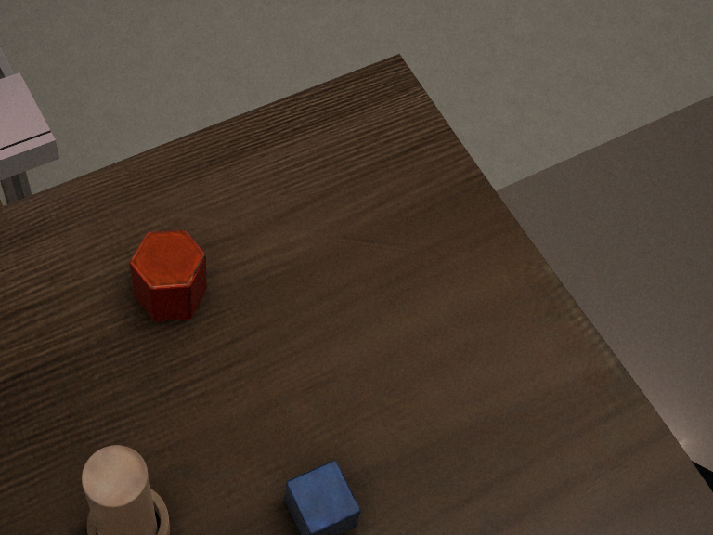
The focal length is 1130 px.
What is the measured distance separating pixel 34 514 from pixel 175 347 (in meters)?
0.12

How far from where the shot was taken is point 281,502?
604mm

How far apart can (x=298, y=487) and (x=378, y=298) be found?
0.14 meters

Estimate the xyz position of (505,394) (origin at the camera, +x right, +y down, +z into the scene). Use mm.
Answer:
(86, 73, 650)

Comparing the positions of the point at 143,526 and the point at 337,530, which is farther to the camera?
the point at 337,530

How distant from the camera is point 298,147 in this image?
0.72m

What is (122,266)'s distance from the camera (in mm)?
666

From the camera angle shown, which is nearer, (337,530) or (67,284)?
(337,530)

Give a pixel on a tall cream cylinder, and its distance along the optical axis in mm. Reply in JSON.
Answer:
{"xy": [125, 492], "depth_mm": 507}

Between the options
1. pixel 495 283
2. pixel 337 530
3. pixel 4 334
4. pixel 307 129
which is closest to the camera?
pixel 337 530

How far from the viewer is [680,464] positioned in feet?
2.10

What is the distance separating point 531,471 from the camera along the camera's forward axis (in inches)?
24.71

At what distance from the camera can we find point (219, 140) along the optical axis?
719mm

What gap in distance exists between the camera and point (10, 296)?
0.65 meters

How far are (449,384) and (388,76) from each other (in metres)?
0.23

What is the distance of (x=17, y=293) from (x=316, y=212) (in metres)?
0.18

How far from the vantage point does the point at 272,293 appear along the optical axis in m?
0.67

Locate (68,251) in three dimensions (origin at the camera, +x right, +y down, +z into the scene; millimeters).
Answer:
(-171, -10, 668)

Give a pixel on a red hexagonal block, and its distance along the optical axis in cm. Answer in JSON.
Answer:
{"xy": [162, 275], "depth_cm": 62.0}
